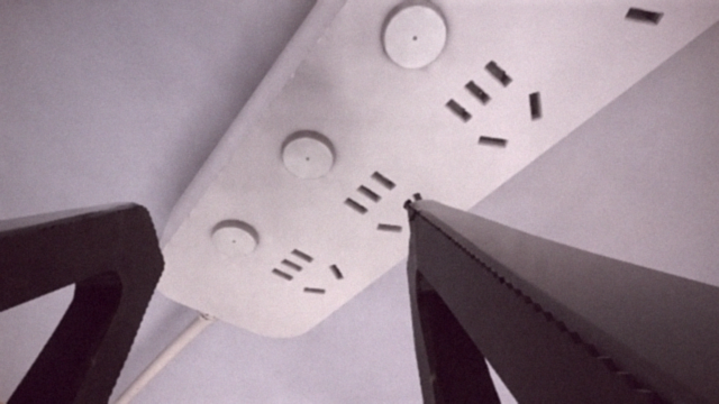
### what depth is the spot at (160, 259) at
8cm

### How far is the white power cord near (190, 331) from me, looking through this camera?
19cm

### Find which of the spot at (236, 249) and the spot at (303, 350) lies farther from the camera.
the spot at (303, 350)

### If you measured straight from the spot at (253, 354) to the white power cord near (190, 331) with a ruler, what would you get?
6cm

